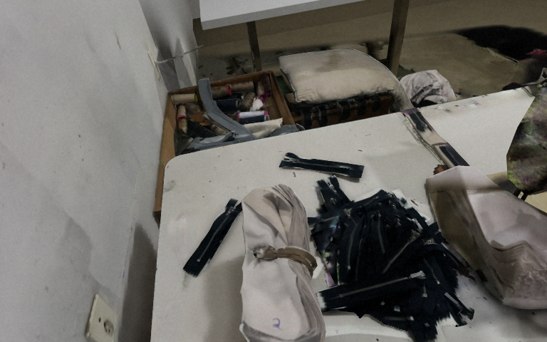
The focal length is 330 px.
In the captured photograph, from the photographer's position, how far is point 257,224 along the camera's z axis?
445mm

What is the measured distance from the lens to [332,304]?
17.35 inches

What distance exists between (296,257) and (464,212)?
0.261m

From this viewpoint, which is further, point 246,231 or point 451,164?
point 451,164

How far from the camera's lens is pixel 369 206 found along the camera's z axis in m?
0.528

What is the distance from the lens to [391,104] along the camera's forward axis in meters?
1.308

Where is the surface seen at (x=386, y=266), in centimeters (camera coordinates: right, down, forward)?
(15.5, 13.2, 45.1)

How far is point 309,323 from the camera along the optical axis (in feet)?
1.131

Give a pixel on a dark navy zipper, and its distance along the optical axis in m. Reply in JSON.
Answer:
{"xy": [369, 293], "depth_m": 0.435}

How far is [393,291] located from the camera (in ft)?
1.400

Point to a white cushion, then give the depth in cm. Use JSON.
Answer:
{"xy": [349, 70], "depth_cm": 125.5}

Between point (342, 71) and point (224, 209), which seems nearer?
point (224, 209)

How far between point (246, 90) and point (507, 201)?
42.92 inches

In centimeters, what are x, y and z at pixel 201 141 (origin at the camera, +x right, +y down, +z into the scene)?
(-25.0, -10.3, 114.6)

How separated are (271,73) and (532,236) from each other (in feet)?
3.645

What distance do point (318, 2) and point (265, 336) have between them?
1.383 metres

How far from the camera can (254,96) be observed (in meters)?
1.335

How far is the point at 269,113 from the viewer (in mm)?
1328

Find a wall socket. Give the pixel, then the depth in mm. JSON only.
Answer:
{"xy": [102, 321], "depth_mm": 538}

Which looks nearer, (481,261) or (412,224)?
(481,261)
